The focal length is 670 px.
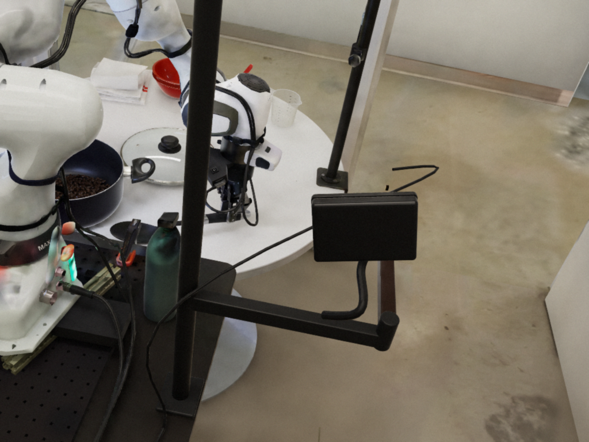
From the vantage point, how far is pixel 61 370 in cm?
103.2

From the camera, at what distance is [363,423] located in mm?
2075

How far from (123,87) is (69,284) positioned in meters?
1.00

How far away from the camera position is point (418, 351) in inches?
91.89

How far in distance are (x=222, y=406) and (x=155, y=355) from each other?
39.85 inches

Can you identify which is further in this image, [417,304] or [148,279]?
[417,304]

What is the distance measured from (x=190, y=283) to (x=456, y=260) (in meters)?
2.04

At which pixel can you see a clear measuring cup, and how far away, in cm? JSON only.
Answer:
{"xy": [281, 112], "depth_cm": 190.6}

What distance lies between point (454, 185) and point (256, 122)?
198.3cm

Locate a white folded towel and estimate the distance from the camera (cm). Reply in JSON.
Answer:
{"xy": [111, 74], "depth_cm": 194.2}

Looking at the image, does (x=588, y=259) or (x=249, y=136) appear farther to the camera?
(x=588, y=259)

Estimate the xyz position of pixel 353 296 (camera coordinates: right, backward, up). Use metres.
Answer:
(0.220, -2.490, -0.280)

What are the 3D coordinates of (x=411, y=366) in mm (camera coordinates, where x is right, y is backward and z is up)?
(400, -2279, -496)

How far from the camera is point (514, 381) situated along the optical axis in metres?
2.30

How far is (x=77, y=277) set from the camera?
3.874 ft

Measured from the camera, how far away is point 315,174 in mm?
1793

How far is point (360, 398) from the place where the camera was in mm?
2146

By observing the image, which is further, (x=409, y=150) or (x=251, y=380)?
(x=409, y=150)

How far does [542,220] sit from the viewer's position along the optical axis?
303.9 cm
